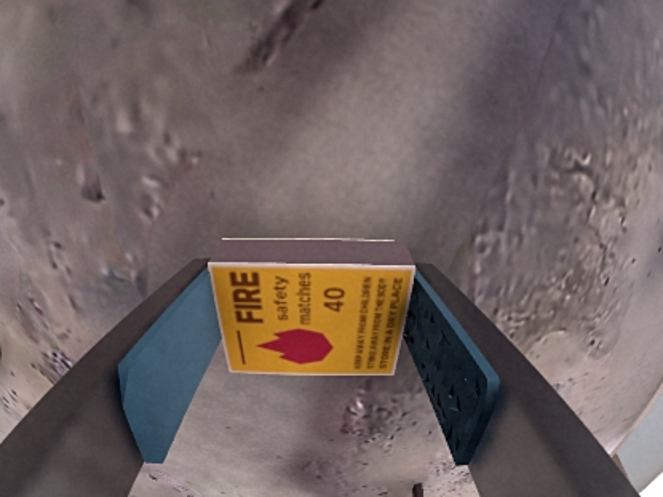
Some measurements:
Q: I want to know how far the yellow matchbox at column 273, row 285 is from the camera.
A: About 3.1 in
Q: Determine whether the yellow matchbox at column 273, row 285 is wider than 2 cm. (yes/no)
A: Yes
